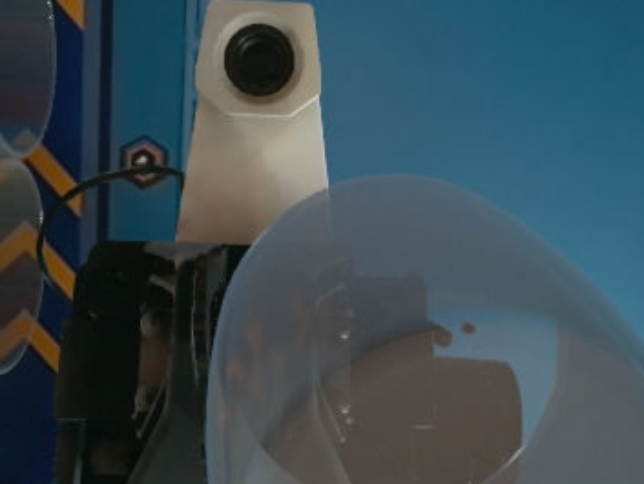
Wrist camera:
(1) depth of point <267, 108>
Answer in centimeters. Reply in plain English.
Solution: Looking through the camera, point <267, 108> is about 22.8 cm away.
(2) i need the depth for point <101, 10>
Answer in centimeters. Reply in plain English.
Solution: From the viewpoint of this photo, point <101, 10> is 72.2 cm away.
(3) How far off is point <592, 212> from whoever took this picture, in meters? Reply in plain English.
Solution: The range from the camera to point <592, 212> is 0.745 m.
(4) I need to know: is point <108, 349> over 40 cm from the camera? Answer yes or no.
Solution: no
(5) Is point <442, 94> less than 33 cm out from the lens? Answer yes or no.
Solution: no
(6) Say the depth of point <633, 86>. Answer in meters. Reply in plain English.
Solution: The distance between the lens and point <633, 86> is 0.732 m.
